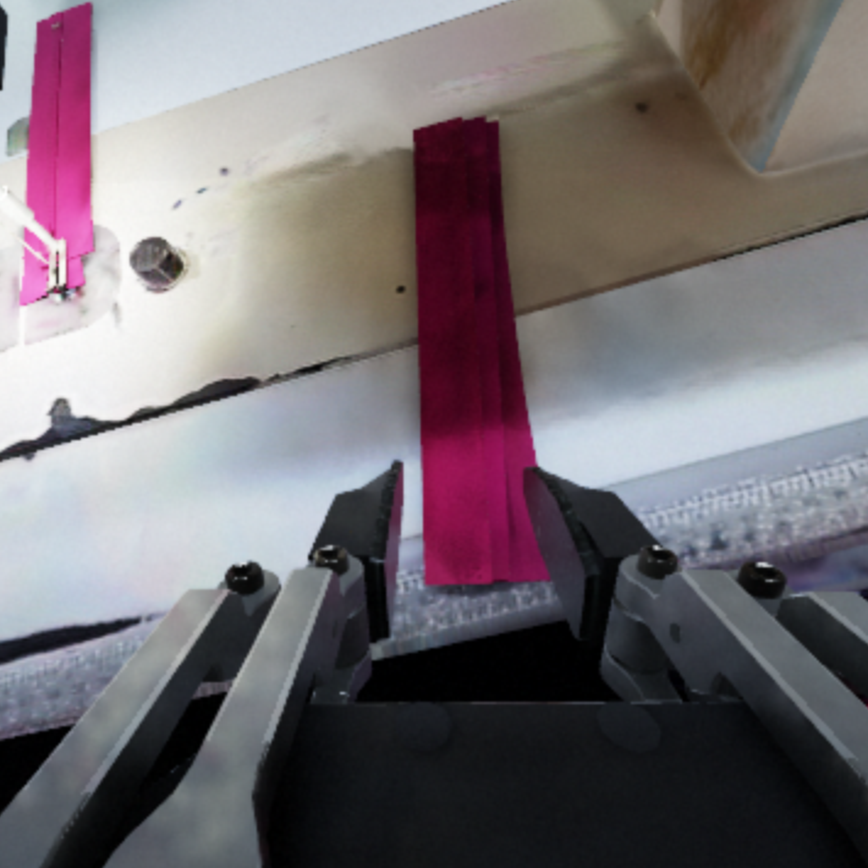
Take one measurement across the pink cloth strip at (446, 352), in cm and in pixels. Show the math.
True size ≈ 2.2 cm
Edge pixels: (418, 354), (476, 350)
Apparent size = sqrt((476 - 418)^2 + (354 - 350)^2) = 58 px
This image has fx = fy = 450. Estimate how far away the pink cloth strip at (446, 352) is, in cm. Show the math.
Depth = focal length * true size / apparent size = 450 * 2.2 / 58 = 17.1 cm
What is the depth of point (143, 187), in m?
0.231
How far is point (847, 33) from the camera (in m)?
0.136
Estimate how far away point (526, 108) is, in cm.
21.1
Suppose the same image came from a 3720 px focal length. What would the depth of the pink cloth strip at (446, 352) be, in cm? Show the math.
Depth = focal length * true size / apparent size = 3720 * 2.2 / 58 = 141.1 cm
